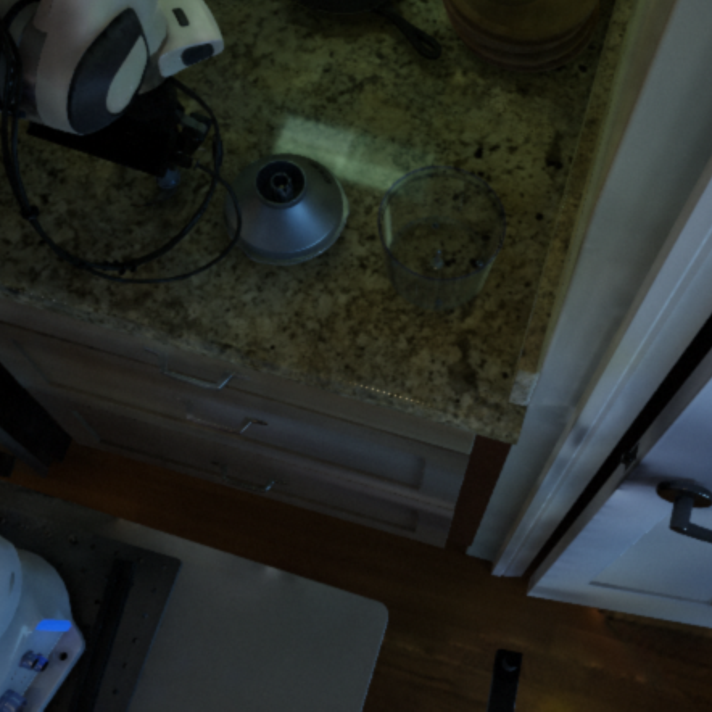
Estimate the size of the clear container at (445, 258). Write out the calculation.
Actual span ~ 15.5 cm
Edge pixels: (406, 300), (465, 171)
Apparent span = sqrt((465 - 406)**2 + (300 - 171)**2) = 142 px
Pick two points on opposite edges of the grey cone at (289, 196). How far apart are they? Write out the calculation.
Actual span ~ 12.8 cm
Edge pixels: (286, 153), (295, 264)
Apparent span = sqrt((295 - 286)**2 + (264 - 153)**2) = 111 px
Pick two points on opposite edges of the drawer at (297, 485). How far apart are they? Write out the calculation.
Actual span ~ 67.6 cm
Edge pixels: (50, 415), (449, 529)
Apparent span = sqrt((449 - 50)**2 + (529 - 415)**2) = 415 px
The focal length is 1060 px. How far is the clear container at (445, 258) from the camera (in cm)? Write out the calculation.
Depth = focal length * actual span / apparent span = 1060 * 15.5 / 142 = 115.7 cm
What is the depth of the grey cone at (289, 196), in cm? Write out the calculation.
Depth = focal length * actual span / apparent span = 1060 * 12.8 / 111 = 122.2 cm
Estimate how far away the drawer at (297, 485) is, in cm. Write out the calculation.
Depth = focal length * actual span / apparent span = 1060 * 67.6 / 415 = 172.7 cm
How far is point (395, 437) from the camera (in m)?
1.313
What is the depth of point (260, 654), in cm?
108.4
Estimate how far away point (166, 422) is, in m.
1.560
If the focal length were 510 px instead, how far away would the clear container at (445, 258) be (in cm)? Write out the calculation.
Depth = focal length * actual span / apparent span = 510 * 15.5 / 142 = 55.7 cm
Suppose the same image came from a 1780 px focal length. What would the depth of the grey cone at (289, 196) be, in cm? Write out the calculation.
Depth = focal length * actual span / apparent span = 1780 * 12.8 / 111 = 205.3 cm
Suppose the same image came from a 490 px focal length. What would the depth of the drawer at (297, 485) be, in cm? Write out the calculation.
Depth = focal length * actual span / apparent span = 490 * 67.6 / 415 = 79.8 cm
